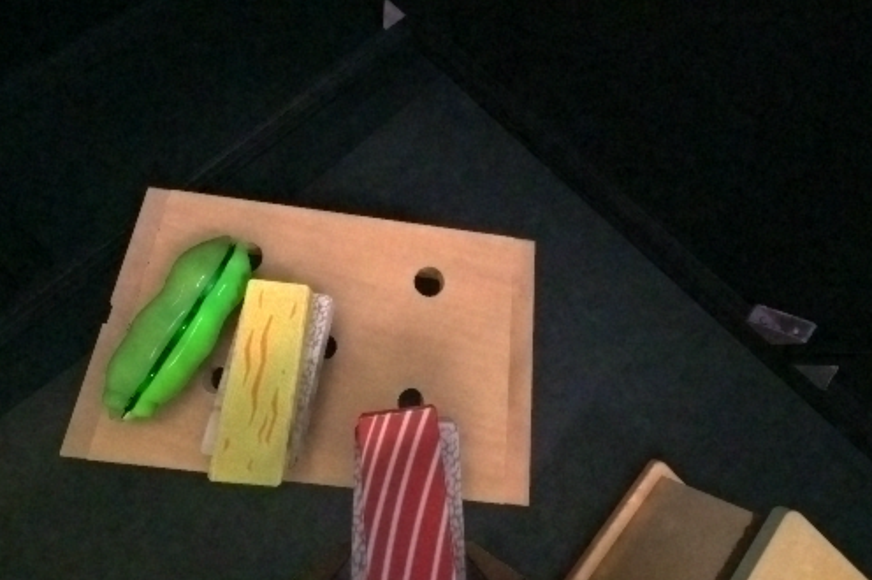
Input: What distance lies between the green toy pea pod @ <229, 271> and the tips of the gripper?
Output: 13.0 cm from the fingertips.
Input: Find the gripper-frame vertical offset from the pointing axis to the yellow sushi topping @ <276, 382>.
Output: You'd move 5.4 cm up.
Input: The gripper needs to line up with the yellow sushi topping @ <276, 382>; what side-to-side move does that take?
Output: Maybe 5.3 cm to the left.
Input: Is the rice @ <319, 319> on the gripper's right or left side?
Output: The answer is left.
